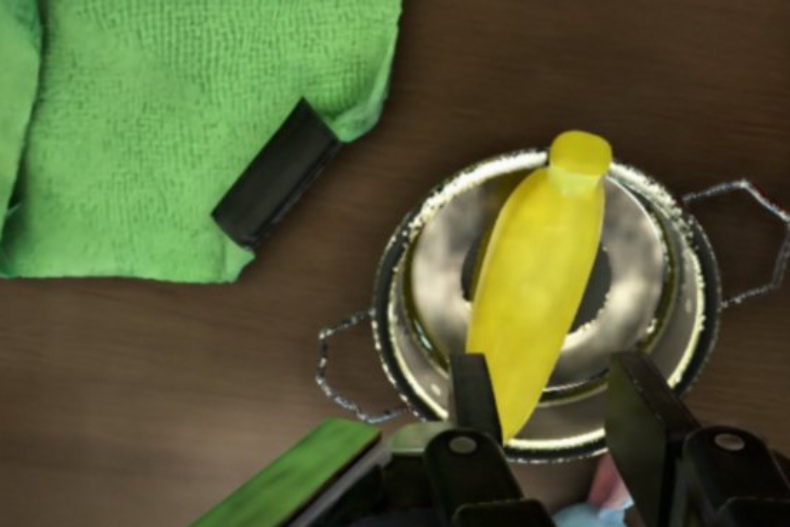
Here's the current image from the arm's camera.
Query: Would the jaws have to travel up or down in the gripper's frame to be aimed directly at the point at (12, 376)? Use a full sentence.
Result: For pointing at the point at (12, 376), the required vertical shift in gripper coordinates is down.
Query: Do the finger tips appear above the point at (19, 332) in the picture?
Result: No.
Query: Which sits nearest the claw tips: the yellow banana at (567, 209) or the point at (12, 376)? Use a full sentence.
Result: When the yellow banana at (567, 209) and the point at (12, 376) are compared by distance to the fingertips, the closer is the yellow banana at (567, 209).
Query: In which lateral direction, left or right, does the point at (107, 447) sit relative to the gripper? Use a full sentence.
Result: Measured against the claw, the point at (107, 447) lies left.
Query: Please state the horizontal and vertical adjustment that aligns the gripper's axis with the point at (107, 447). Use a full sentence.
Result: Aligning the claw with the point at (107, 447) in gripper coordinates takes 14.1 centimetres to the left and 7.5 centimetres down.
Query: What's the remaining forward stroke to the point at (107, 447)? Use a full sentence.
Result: The fingertips would draw level with the point at (107, 447) after a forward move of 11.0 centimetres.
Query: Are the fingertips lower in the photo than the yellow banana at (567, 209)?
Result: Yes.
